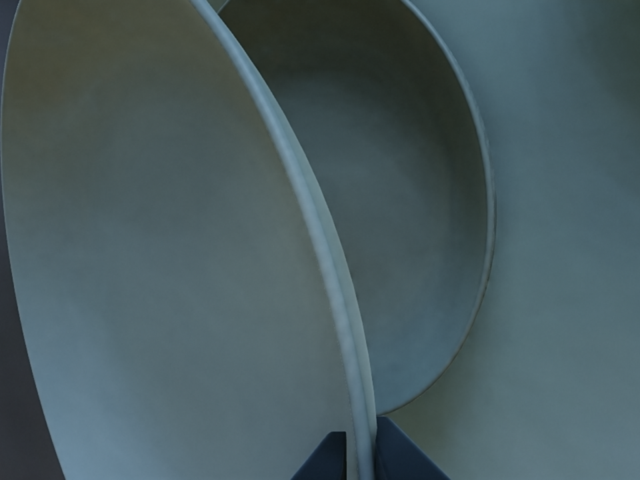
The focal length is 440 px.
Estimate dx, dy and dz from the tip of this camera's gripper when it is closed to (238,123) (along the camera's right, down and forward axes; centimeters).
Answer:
(-2.5, -6.5, 2.5)

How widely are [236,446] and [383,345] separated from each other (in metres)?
0.084

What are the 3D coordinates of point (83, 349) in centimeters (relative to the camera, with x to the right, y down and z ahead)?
(-10.0, 4.6, 19.6)

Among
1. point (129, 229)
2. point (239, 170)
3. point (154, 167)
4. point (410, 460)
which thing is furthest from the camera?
point (129, 229)

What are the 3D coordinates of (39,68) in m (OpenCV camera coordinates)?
(-0.089, -0.055, 0.148)

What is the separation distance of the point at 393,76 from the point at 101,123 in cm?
10.7

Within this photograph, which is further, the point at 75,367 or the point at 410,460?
the point at 75,367

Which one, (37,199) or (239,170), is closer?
(239,170)

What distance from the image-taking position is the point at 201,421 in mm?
146

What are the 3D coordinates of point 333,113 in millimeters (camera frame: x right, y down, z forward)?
(6, -58, 200)

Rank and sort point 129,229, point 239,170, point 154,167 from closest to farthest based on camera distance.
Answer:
point 239,170, point 154,167, point 129,229

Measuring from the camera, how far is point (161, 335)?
0.158m

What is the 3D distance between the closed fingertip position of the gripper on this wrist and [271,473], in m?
0.053

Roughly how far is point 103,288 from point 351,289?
0.156 m

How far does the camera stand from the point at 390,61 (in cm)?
16.9

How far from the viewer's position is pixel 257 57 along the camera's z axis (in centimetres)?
21.9

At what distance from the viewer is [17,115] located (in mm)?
163

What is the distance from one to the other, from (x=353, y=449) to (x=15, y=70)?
15.5 centimetres

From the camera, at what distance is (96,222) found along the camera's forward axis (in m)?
0.181

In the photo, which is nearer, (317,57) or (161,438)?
(161,438)

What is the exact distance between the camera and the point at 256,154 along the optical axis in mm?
100

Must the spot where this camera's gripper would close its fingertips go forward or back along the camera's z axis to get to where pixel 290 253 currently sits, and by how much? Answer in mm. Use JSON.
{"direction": "forward", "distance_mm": 21}

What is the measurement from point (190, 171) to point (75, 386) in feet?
0.408

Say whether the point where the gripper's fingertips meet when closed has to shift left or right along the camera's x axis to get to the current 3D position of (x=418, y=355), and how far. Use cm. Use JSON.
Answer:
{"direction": "right", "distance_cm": 3.2}

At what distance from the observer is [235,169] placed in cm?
11.0

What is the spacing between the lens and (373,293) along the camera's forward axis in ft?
0.658

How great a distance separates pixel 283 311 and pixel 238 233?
24mm
